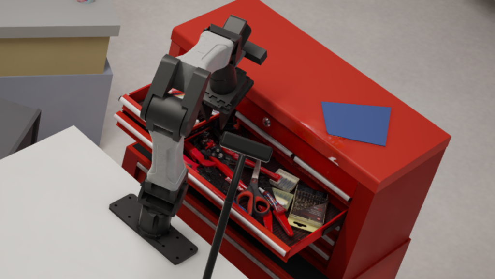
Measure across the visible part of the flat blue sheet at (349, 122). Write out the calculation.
Physical size ~ 14.2 cm
Endpoints: (324, 121), (388, 126)
Apparent size = sqrt((388 - 324)**2 + (126 - 121)**2) = 64 px
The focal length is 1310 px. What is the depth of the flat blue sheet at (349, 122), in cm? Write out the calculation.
Depth = focal length * physical size / apparent size = 1310 * 14.2 / 64 = 290.7 cm
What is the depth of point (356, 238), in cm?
274.9
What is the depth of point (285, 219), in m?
2.71
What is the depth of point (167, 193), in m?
2.55
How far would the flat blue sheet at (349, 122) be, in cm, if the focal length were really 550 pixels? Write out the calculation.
Depth = focal length * physical size / apparent size = 550 * 14.2 / 64 = 122.0 cm
